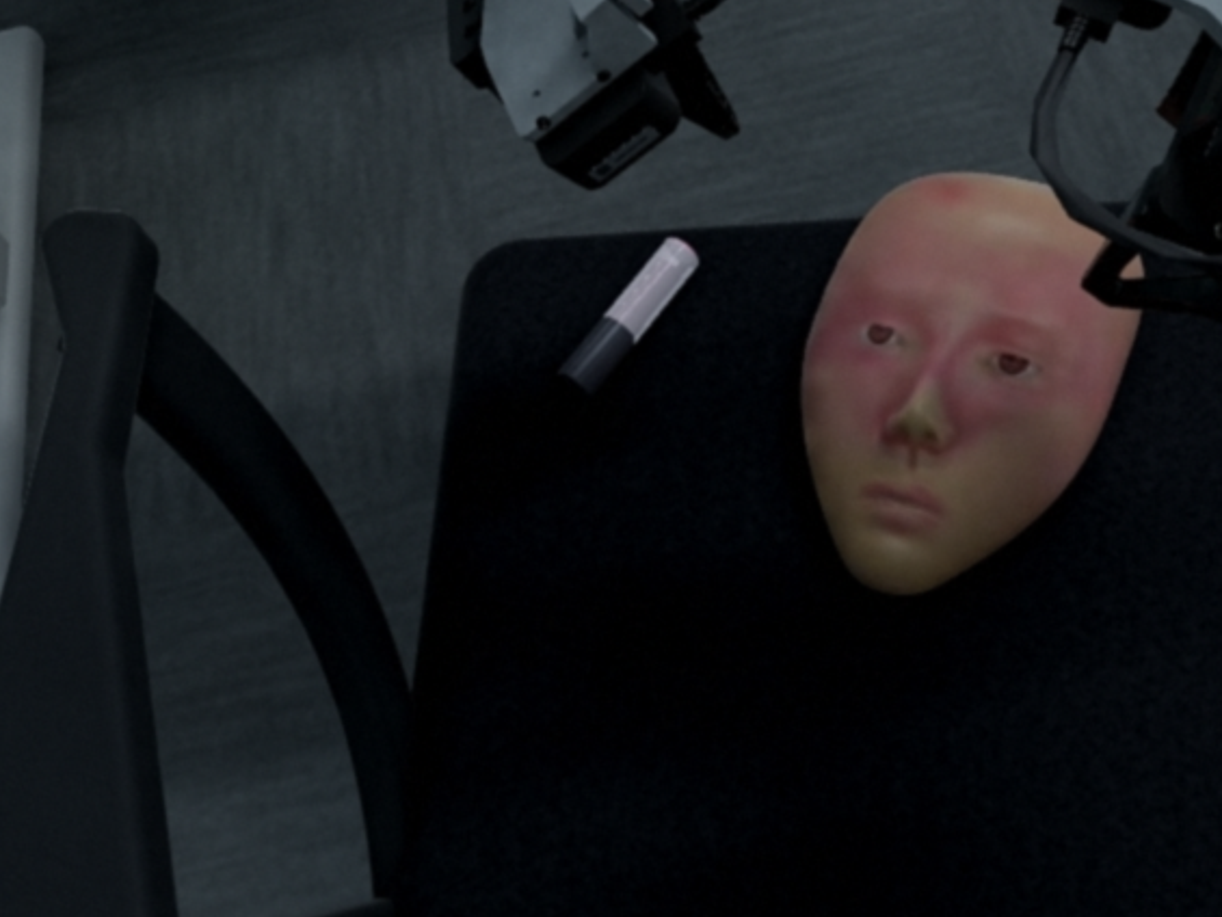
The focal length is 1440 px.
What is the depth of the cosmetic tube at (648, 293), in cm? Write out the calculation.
Real size ≈ 5.1 cm
Opposite edges: (623, 325), (687, 245)
Size in the image = √((687 - 623)² + (325 - 245)²) = 102 px
Distance = focal length · real size / size in the image = 1440 · 5.1 / 102 = 72.0 cm
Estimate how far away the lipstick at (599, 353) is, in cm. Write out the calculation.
Real size ≈ 4.0 cm
Opposite edges: (569, 391), (622, 325)
Size in the image = √((622 - 569)² + (391 - 325)²) = 85 px
Distance = focal length · real size / size in the image = 1440 · 4.0 / 85 = 67.8 cm
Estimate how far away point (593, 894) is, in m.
0.57
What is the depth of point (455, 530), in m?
0.66
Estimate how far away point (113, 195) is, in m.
1.43
